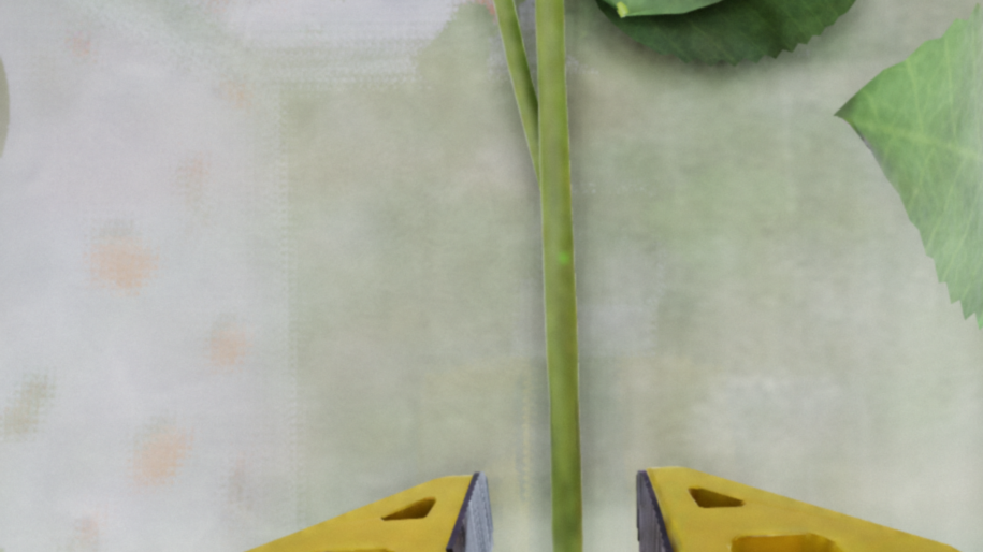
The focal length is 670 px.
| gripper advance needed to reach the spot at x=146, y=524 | 18 millimeters. |
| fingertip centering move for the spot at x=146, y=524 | Left 74 millimeters; down 23 millimeters. |
